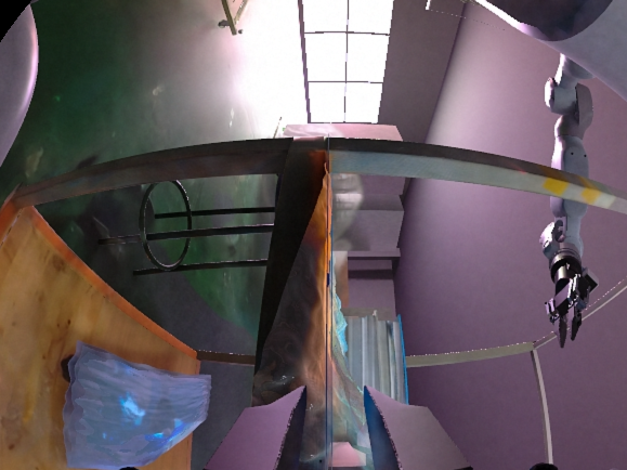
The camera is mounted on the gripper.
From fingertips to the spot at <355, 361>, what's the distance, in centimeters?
approx. 40.7 centimeters

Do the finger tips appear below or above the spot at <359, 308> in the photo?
below

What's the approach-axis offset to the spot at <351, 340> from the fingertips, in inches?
approx. 16.1 inches

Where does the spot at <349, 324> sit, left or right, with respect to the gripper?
right

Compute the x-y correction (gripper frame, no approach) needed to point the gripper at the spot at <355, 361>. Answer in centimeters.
right: 4.1 centimeters, down: 11.3 centimeters

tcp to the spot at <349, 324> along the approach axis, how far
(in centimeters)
approx. 42.6 centimeters

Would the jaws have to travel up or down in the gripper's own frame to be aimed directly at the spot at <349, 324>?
down

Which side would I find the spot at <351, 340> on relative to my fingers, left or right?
right

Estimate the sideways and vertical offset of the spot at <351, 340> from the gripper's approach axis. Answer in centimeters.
right: 3.4 centimeters, down: 7.9 centimeters

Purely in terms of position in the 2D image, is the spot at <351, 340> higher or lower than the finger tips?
higher

